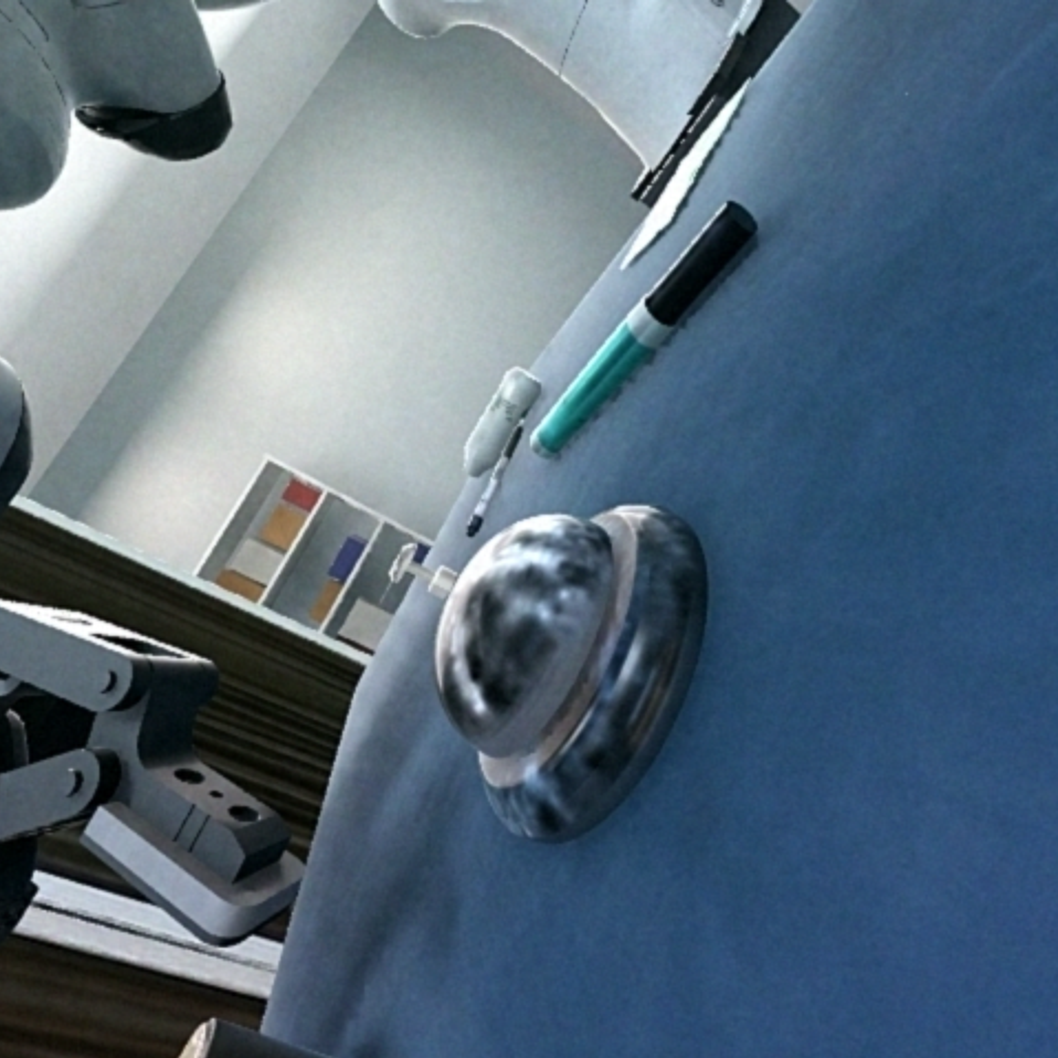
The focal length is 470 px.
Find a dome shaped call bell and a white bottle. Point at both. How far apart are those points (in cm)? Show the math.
Dome shaped call bell: at (520, 657), depth ≈ 8.9 cm
White bottle: at (509, 403), depth ≈ 46.7 cm
Gap across the image ≈ 15.0 cm
Depth gap = 46.7 - 8.9 = 37.8 cm
Straight-line distance = √(gap across the image² + depth gap²) = √(15.0² + 37.8²) = 40.7 cm
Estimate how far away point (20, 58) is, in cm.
27.1
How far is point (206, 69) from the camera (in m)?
0.384
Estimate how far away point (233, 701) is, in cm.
79.7
